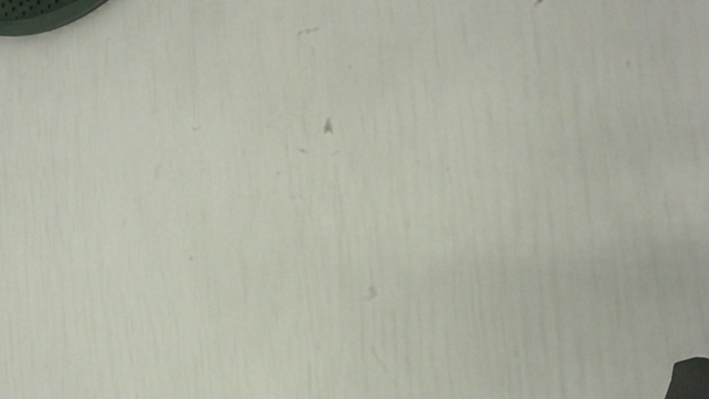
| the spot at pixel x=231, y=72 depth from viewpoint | 39 cm. |
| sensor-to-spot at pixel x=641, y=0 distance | 32 cm. |
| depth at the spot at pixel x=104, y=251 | 42 cm. |
